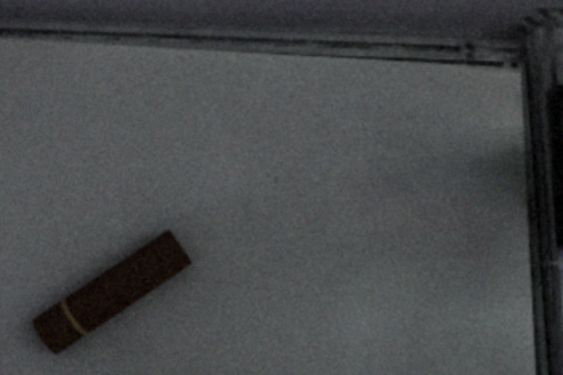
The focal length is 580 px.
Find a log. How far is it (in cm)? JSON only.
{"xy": [85, 319], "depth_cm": 59.1}
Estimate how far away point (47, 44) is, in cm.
67.9
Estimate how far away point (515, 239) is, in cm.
68.1
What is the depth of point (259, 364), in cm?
63.7
